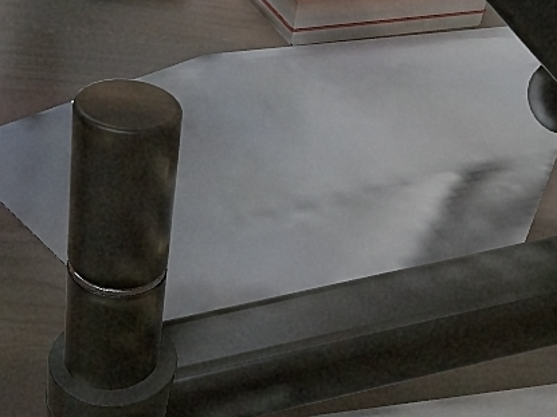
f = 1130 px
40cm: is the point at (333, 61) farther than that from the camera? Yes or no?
yes
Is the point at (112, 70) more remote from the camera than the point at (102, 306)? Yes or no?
yes
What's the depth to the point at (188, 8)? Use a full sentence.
Looking through the camera, the point at (188, 8) is about 87.0cm away.
